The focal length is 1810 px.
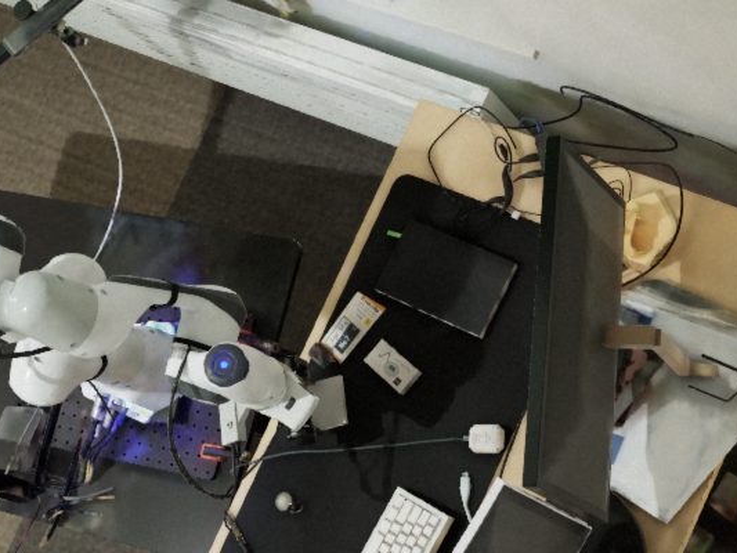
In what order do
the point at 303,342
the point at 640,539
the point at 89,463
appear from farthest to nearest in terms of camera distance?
the point at 303,342 > the point at 89,463 > the point at 640,539

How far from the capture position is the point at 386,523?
118.15 inches

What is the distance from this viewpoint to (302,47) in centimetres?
353.9

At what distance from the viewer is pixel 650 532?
2854 millimetres

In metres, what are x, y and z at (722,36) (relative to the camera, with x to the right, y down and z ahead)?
(0.513, -0.348, 2.620)

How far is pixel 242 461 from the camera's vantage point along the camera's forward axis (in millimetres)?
3211

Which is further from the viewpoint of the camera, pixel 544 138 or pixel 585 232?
pixel 544 138

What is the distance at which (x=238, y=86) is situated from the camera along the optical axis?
4.066 metres

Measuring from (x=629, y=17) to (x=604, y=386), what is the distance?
0.558m

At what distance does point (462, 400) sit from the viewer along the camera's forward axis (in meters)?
3.038

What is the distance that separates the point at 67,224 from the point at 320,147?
33.27 inches

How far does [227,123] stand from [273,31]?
73.2cm

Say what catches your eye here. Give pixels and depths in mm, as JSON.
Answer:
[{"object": "monitor", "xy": [571, 286], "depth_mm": 2616}, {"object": "small white box", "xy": [394, 373], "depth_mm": 3083}, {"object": "flat packaging", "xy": [351, 315], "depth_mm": 3160}, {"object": "flat rectangular slab", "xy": [470, 275], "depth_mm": 3076}]

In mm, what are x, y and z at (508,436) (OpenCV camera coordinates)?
(231, 264, 2988)

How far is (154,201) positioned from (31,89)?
0.504 metres

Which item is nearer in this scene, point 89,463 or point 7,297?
point 7,297

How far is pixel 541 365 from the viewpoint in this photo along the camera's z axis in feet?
8.359

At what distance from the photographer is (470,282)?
307.3cm
